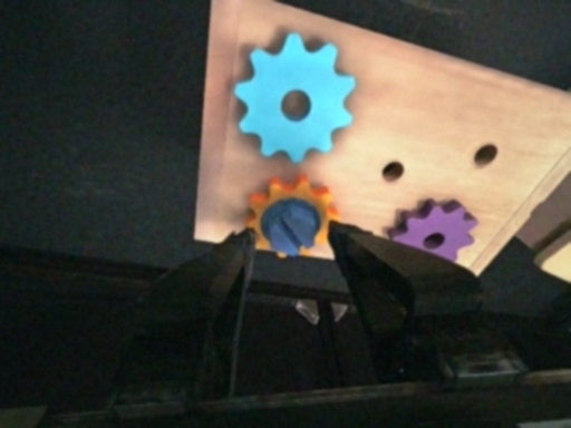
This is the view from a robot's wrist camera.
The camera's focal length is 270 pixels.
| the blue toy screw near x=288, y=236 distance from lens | 5.6 inches |
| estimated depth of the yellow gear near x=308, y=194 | 5.6 inches |
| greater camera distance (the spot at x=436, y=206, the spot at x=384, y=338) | the spot at x=436, y=206 |
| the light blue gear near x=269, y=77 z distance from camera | 4.4 inches |
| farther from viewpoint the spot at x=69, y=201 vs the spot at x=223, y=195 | the spot at x=69, y=201 |
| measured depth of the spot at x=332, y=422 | 2.1 inches |
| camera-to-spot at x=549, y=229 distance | 9.3 inches |
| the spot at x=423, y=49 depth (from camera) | 4.6 inches |
